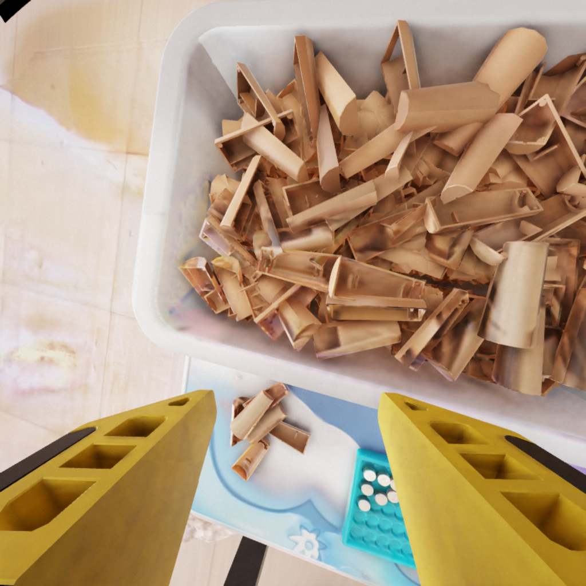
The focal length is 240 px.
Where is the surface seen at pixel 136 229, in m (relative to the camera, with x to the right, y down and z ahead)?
(-0.591, -0.241, 0.896)

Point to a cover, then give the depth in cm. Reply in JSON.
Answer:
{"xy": [241, 424], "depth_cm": 23.2}

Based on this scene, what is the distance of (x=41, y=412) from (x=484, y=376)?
63.12 inches

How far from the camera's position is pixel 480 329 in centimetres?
11.9

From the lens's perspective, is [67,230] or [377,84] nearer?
[377,84]

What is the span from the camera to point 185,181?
15.3 centimetres

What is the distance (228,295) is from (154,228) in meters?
0.061

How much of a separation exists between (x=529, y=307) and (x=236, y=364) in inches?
5.76

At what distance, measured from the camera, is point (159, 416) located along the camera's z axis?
6.9 cm

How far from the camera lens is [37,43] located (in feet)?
3.101

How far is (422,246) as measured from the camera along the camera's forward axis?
0.142 m

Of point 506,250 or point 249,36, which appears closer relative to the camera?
point 506,250

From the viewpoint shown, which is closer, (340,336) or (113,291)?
(340,336)

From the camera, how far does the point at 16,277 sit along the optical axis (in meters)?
1.038

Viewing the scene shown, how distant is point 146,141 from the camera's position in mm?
867

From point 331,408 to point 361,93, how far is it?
0.261 meters

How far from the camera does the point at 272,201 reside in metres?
0.156

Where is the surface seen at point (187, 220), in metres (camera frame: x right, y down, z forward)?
(-0.072, -0.049, 0.161)
